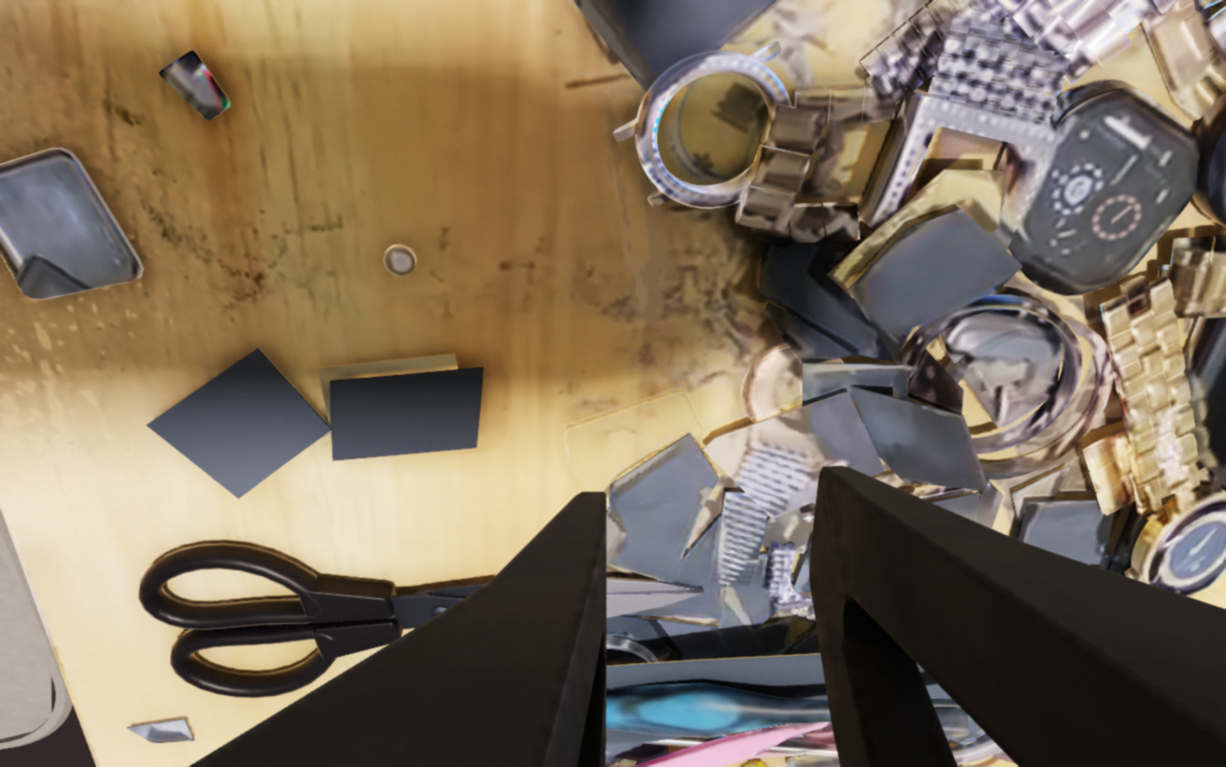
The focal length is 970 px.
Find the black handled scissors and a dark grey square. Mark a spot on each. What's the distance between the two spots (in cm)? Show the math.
Black handled scissors: pixel (359, 611), depth ≈ 31.4 cm
Dark grey square: pixel (225, 419), depth ≈ 27.9 cm
Difference across the image ≈ 7.0 cm
Depth difference = 31.4 − 27.9 = 3.5 cm
Straight-line distance = √(difference across the image² + depth difference²) = √(7.0² + 3.5²) = 7.8 cm
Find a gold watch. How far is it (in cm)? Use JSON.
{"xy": [1130, 464], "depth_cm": 28.3}
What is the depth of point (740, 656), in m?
0.335
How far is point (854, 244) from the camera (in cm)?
24.8
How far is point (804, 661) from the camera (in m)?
0.308
